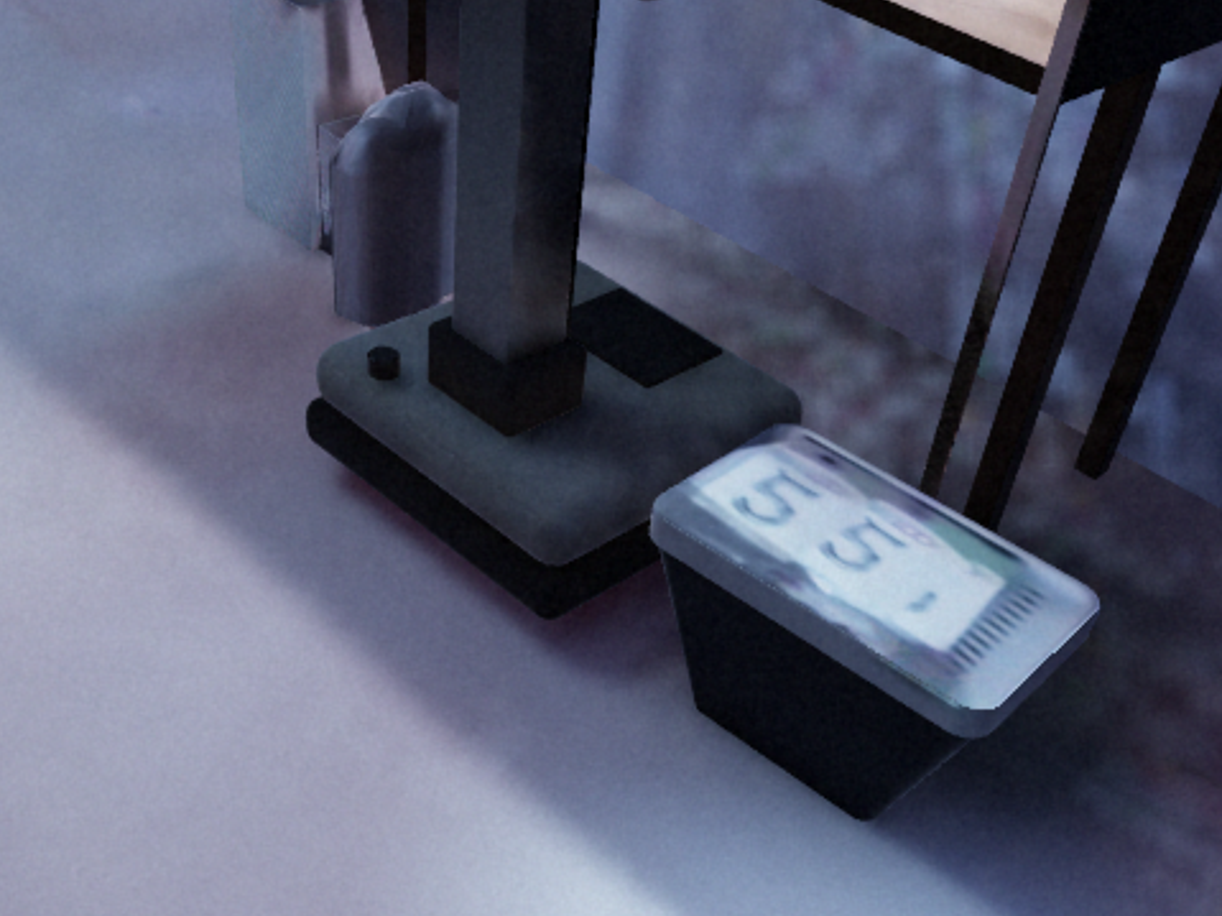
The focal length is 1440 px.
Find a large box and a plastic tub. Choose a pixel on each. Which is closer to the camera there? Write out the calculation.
Large box: pixel (284, 52), depth ≈ 218.9 cm
Plastic tub: pixel (802, 626), depth ≈ 149.1 cm
Comparison: 149.1 < 218.9
Closer to the camera: plastic tub
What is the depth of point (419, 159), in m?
2.117
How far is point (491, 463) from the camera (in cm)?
170.8
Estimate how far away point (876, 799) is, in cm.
157.5
